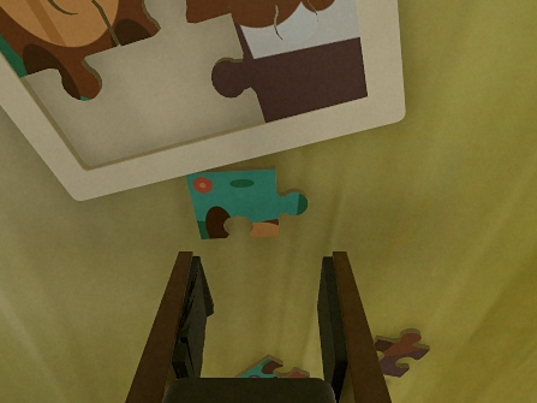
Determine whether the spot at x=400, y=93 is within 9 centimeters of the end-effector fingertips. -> yes
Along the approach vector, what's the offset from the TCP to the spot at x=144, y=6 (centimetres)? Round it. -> Approx. 2 centimeters.
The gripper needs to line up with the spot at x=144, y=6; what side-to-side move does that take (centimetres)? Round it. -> It comes to 3 centimeters to the left.
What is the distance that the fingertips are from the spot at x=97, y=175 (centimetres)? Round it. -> It's 6 centimeters.
